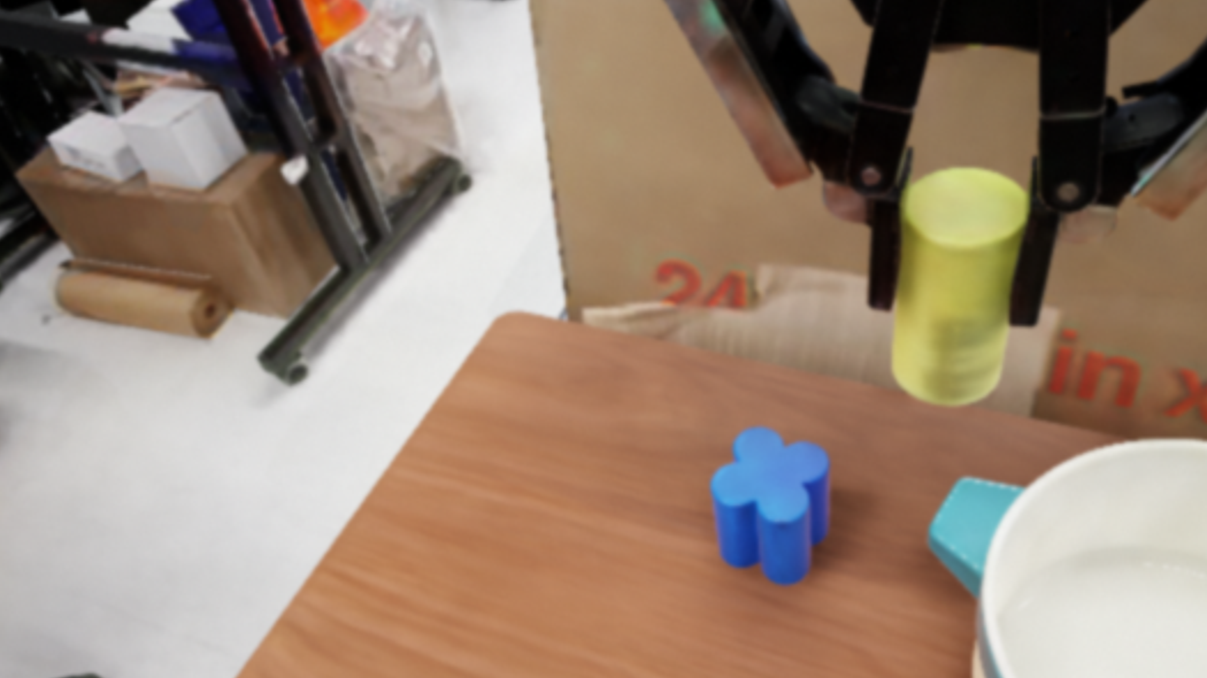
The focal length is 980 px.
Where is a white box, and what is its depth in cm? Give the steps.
Pixel: (182, 122)
Endpoints: (156, 90), (212, 181)
Size in the image = sqrt((212 - 156)**2 + (181 - 90)**2) = 107 px
True size ~ 15.8 cm
Distance from the camera = focal length * true size / size in the image = 980 * 15.8 / 107 = 144.7 cm
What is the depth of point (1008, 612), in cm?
32.8
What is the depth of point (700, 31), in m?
0.201
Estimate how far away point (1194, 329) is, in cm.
37.4
